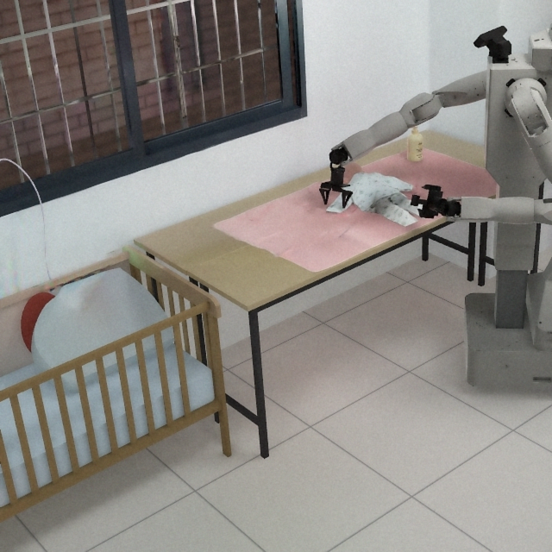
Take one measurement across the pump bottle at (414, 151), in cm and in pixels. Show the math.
Real size ≈ 12.6 cm
Edge pixels: (414, 135), (414, 161)
Apparent size = 161 − 135 = 26 px
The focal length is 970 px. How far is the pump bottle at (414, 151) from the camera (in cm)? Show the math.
Depth = focal length × real size / apparent size = 970 × 12.6 / 26 = 470.1 cm
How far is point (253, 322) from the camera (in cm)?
367.6
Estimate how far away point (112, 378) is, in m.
3.824
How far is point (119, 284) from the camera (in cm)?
401.7
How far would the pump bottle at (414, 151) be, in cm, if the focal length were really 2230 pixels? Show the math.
Depth = focal length × real size / apparent size = 2230 × 12.6 / 26 = 1080.7 cm
